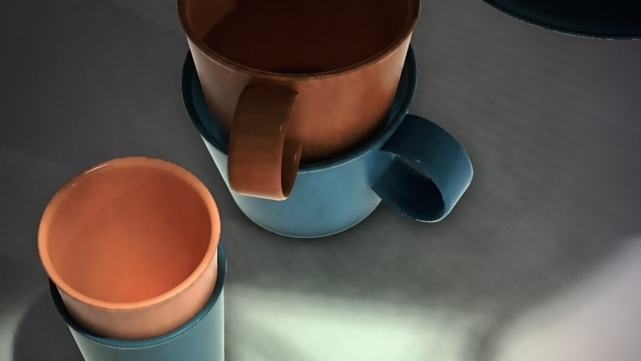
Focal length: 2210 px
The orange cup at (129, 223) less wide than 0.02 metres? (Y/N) N
